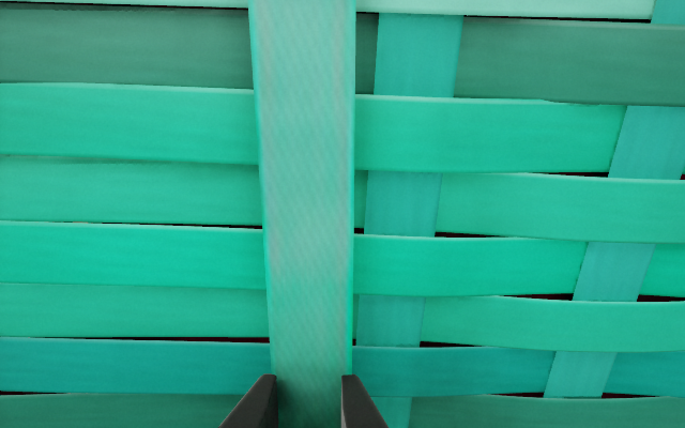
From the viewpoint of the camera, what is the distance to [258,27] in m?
0.08

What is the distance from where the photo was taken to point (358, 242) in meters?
0.13

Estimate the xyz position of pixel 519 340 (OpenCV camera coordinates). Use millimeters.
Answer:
(44, 31, 139)

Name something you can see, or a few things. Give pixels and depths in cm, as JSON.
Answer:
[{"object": "green strip", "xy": [308, 381], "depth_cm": 11.0}]

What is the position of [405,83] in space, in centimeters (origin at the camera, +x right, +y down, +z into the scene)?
(1.2, -2.6, 11.1)

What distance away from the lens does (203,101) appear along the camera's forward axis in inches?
4.49

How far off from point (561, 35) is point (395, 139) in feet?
0.12

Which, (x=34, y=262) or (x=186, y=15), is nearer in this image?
(x=186, y=15)

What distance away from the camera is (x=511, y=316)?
0.445ft

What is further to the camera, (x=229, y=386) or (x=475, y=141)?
(x=229, y=386)

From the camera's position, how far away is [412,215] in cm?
12.5

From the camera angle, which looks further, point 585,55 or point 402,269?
point 402,269

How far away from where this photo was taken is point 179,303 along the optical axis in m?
0.14

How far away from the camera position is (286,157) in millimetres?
91

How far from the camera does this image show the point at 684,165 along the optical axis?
120mm

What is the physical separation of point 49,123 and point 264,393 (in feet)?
0.23
